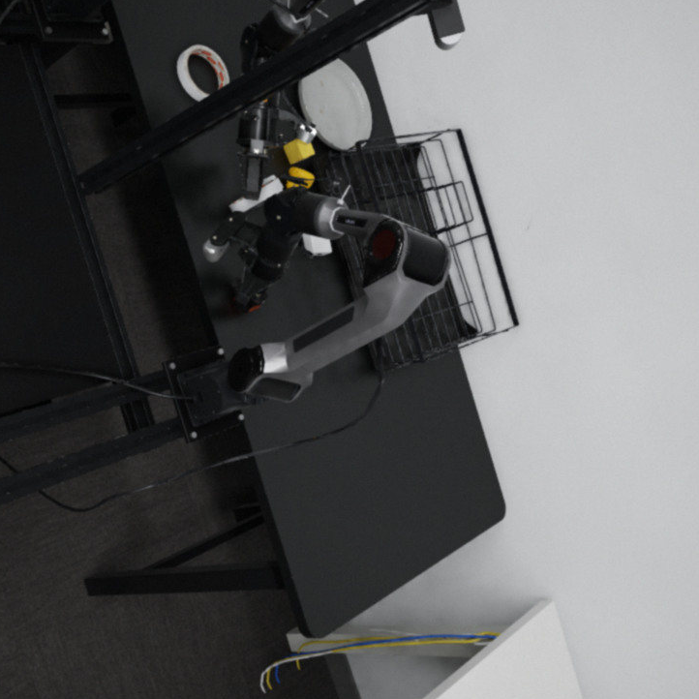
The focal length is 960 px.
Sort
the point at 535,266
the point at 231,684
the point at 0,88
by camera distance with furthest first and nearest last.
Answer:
the point at 231,684 → the point at 535,266 → the point at 0,88

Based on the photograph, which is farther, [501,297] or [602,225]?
[501,297]

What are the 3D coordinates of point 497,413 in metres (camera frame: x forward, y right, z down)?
(1.963, 0.301, 0.131)

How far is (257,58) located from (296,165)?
28.1cm

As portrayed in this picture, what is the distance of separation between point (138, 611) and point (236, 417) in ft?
2.917

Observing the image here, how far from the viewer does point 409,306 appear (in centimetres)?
117.9

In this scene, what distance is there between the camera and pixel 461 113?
1.857 meters

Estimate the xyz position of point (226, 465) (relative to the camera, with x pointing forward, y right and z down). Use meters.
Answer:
(2.390, -0.307, 0.288)

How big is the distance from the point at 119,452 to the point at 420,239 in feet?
1.661

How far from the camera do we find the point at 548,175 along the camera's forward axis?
176.8 cm

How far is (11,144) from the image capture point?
1304 millimetres

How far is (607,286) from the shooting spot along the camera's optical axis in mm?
1741

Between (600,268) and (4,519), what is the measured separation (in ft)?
4.193

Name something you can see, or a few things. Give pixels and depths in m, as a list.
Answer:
- black dish rack (513, 312): 1.864 m

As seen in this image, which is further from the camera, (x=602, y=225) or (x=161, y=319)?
(x=161, y=319)

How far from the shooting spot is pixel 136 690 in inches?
82.39

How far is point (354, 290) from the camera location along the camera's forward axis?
1.737 meters

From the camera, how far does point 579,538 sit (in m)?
1.915
